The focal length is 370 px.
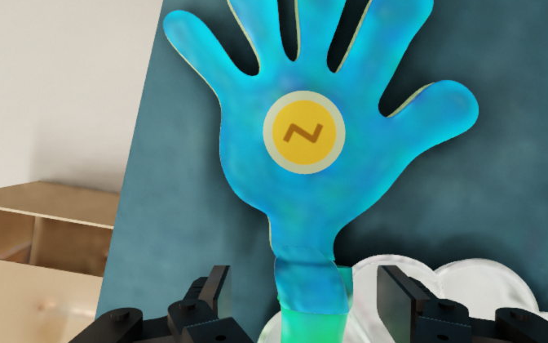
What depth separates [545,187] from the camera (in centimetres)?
17.6

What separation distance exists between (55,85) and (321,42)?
0.86 metres

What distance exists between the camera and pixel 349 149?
0.15 m

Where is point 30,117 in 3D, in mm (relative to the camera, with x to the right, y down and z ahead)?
(-551, -123, 838)

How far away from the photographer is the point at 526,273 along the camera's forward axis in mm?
180

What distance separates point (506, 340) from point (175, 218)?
0.445 feet

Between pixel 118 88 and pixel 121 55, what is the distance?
0.07 metres

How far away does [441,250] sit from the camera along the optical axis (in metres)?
0.18

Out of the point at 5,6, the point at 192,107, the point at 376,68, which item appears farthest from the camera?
the point at 5,6

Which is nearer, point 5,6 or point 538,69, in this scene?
point 538,69

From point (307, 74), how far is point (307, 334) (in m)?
0.11

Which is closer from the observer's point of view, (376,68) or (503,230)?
(376,68)

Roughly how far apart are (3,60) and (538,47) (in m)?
1.00

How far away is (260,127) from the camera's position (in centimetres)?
15.4

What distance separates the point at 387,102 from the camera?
173 mm

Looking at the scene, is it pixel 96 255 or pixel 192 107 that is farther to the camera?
pixel 96 255

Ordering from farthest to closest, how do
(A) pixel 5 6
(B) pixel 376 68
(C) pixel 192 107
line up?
(A) pixel 5 6
(C) pixel 192 107
(B) pixel 376 68

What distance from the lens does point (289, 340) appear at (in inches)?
6.17

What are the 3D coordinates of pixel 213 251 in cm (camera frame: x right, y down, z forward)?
(-2.9, 3.9, 17.9)

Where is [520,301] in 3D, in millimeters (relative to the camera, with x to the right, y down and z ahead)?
(114, 60, 175)

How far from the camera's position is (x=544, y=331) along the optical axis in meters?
0.10

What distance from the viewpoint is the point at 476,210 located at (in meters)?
0.18

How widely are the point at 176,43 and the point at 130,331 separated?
0.11m
